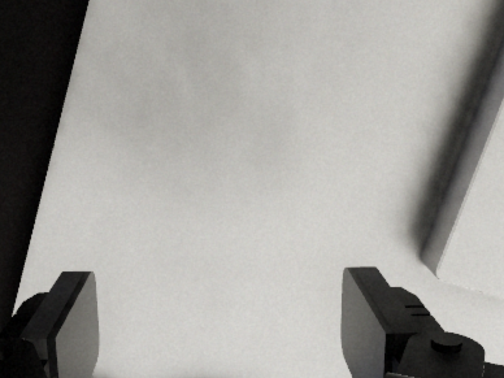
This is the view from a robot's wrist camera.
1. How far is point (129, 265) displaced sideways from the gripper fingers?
left: 27 mm
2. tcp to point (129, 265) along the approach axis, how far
45 mm
